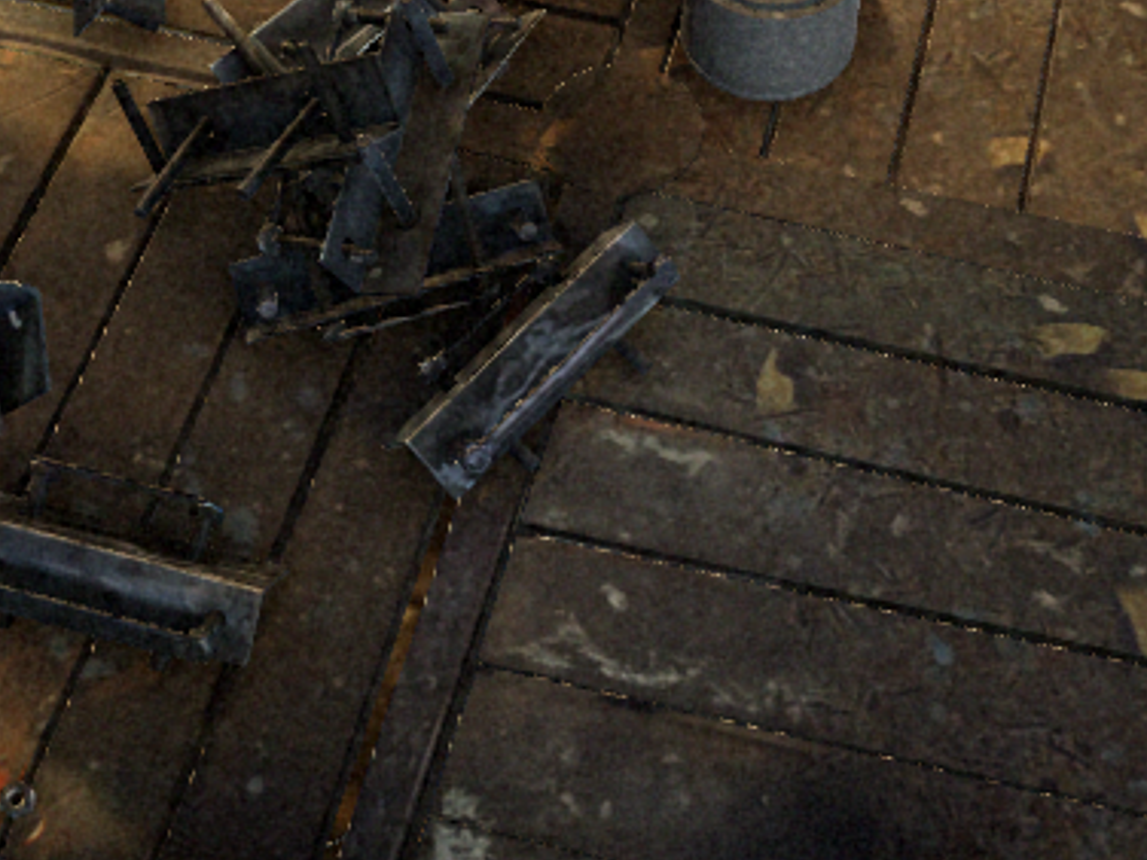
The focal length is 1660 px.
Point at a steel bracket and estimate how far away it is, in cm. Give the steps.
Location: (483, 391)
Edge pixels: (424, 463), (662, 256)
Apparent span = sqrt((662 - 424)^2 + (463 - 256)^2) = 315 px
Actual span ≈ 13.9 cm
Depth = focal length * actual span / apparent span = 1660 * 13.9 / 315 = 73.3 cm
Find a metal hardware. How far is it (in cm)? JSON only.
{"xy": [44, 608], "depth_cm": 67.2}
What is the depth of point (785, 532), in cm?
71.7
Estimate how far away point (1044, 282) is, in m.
0.776
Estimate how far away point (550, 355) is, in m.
0.734
